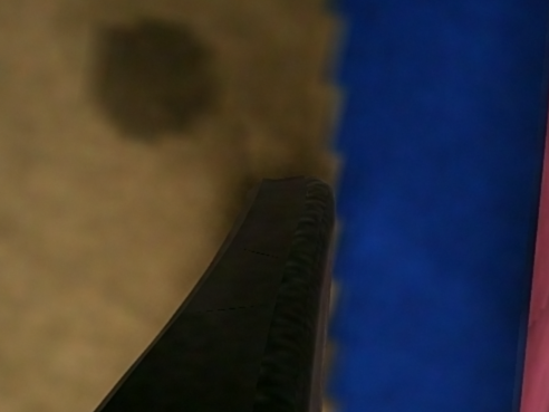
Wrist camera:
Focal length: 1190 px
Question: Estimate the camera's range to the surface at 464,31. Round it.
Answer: Roughly 8 centimeters.

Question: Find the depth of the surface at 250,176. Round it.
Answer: Roughly 8 centimeters.

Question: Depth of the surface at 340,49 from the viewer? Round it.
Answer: Roughly 8 centimeters.

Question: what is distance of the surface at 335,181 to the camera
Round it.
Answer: Roughly 8 centimeters.

